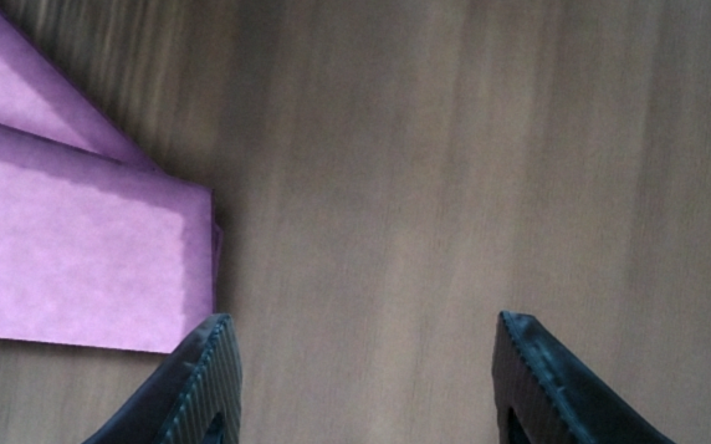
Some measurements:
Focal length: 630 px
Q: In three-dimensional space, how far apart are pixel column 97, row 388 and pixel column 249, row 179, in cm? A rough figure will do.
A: 6 cm.
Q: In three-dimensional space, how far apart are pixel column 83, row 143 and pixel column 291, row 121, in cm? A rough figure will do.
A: 5 cm.
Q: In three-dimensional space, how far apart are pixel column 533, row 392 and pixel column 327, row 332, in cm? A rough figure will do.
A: 10 cm.
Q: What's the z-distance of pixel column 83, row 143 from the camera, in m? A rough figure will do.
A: 0.14 m.
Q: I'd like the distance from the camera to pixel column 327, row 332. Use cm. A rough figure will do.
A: 17 cm.
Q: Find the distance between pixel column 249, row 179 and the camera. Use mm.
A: 162 mm.
